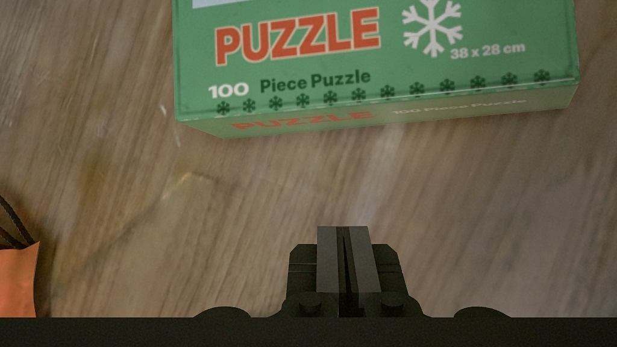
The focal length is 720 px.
Query: Which way and how far, horizontally and vertically, to line the fingers up with the surface at column 328, row 17?
Result: 0.001 m to the left and 0.048 m up
Query: What's the distance between the gripper's fingertips and the surface at column 127, row 191?
Result: 0.191 m
Query: How distant is the surface at column 399, row 17 from the gripper fingertips?
Result: 0.117 m
Query: Would the surface at column 328, row 17 remain out ahead of the end effector after it moves 0.045 m forward?
Result: Yes
